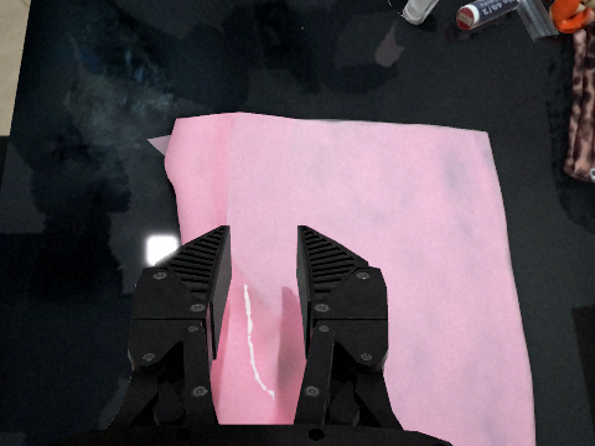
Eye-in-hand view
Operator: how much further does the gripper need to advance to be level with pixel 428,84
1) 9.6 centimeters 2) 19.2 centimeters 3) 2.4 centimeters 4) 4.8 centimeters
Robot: 2
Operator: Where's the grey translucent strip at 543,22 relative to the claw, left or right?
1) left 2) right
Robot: 2
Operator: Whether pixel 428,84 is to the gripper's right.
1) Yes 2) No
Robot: 1
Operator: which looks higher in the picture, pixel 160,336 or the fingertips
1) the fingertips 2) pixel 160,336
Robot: 1
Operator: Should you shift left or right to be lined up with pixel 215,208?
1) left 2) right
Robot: 1
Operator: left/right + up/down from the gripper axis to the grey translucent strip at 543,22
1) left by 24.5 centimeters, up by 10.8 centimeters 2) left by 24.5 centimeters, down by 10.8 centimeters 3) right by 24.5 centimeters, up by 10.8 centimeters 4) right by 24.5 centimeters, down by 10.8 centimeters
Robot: 3
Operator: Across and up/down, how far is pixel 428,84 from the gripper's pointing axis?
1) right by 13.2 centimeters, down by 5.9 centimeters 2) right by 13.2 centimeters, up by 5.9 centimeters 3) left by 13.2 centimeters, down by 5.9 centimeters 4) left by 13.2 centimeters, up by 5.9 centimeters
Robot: 2
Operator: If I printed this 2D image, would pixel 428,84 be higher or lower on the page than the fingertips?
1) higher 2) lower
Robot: 1
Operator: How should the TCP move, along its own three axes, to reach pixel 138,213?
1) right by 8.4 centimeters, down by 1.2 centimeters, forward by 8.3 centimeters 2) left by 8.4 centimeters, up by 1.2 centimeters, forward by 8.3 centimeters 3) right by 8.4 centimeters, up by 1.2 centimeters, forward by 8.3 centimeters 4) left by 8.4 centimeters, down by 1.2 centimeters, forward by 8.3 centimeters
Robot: 4
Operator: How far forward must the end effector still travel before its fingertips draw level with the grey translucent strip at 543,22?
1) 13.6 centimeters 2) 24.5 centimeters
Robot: 2
